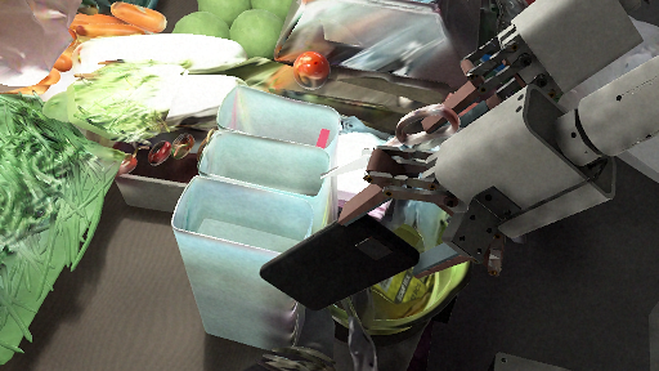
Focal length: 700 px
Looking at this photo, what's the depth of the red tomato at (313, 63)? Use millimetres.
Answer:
1109 mm from the camera.
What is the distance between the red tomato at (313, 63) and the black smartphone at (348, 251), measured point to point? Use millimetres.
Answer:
About 573 mm.
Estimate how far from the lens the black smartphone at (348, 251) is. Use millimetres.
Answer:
595 mm.
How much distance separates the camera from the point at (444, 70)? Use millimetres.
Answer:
Around 1126 mm.
